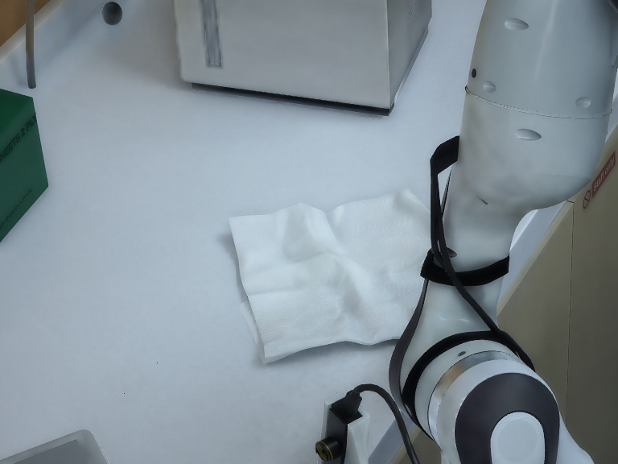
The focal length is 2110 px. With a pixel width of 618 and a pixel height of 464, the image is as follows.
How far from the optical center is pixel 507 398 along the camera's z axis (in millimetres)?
1623

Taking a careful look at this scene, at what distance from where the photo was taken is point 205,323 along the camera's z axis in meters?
2.031

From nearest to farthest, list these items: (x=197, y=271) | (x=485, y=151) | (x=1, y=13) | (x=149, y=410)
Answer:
(x=485, y=151), (x=149, y=410), (x=197, y=271), (x=1, y=13)

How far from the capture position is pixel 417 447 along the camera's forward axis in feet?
6.687

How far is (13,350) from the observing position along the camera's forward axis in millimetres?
2016

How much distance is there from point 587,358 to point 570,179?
957mm

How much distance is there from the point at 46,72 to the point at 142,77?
111mm

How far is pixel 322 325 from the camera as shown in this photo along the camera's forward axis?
200.4cm

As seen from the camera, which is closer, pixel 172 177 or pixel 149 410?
pixel 149 410

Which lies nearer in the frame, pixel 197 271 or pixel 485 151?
pixel 485 151

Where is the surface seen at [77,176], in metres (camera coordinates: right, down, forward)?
(-0.243, -0.059, 2.217)

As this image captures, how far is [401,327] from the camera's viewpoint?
2.001m

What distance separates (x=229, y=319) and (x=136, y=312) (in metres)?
0.092

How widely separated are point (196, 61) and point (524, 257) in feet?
1.401

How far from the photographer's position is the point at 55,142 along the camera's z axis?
226.3 cm

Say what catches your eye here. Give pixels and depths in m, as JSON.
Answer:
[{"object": "white cloth", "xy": [322, 264], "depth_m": 2.053}]

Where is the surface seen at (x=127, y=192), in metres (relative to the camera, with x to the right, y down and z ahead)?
(-0.188, -0.040, 2.191)

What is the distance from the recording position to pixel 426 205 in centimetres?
214.9
